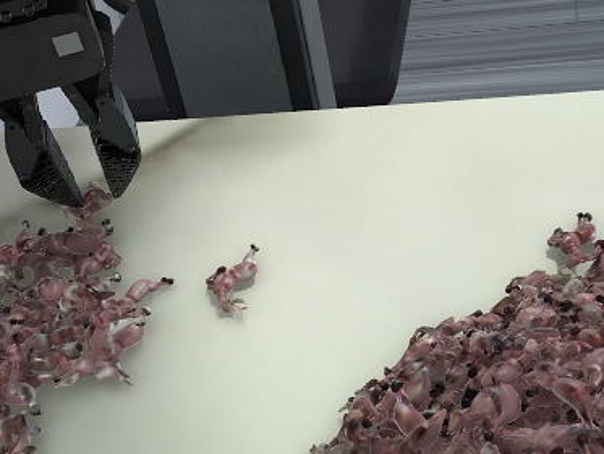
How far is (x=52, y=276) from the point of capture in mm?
662

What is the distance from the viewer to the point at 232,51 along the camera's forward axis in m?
0.976

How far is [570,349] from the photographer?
1.601 ft

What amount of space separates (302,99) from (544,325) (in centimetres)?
53.1

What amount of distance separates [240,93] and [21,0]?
1.563 ft

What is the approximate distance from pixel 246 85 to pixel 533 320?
1.797ft

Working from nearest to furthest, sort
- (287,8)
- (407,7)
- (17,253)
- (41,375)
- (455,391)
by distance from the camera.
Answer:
1. (455,391)
2. (41,375)
3. (17,253)
4. (287,8)
5. (407,7)

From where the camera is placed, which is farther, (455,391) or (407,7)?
(407,7)

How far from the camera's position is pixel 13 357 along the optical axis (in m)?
0.598

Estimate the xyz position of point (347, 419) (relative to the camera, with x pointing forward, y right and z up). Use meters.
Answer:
(0.519, 0.022, -0.092)

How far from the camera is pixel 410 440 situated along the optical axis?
1.581 ft

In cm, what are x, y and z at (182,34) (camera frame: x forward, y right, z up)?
(97.4, -10.9, 17.4)

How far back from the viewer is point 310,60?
3.255ft

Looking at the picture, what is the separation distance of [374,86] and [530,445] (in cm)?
101.9

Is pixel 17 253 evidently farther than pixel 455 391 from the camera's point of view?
Yes

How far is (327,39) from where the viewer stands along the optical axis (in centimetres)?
153.2

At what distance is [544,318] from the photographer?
1.669ft
